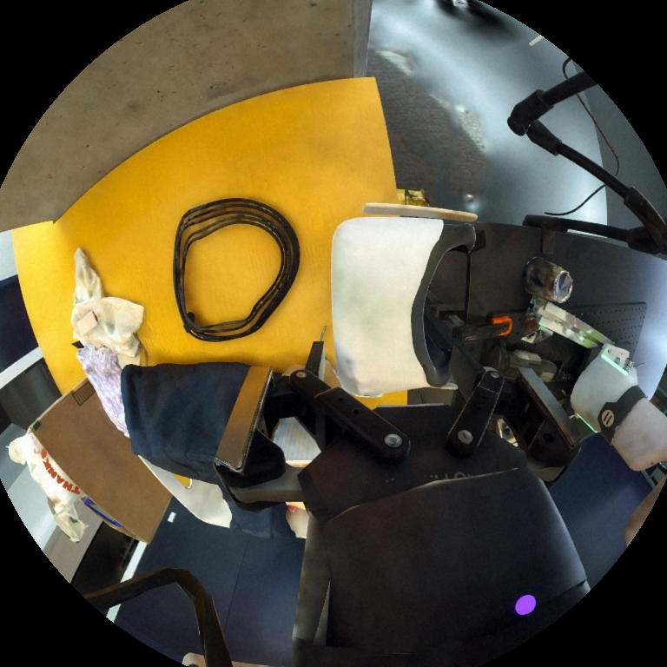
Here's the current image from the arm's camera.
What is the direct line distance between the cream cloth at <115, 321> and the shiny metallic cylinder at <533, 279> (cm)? approximately 77 cm
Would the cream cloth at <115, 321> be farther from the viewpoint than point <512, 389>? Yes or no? yes
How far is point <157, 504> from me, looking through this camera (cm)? approximately 51 cm
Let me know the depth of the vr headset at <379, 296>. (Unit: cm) approximately 19 cm
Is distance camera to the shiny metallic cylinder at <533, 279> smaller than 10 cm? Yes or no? no
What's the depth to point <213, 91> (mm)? approximately 191 mm
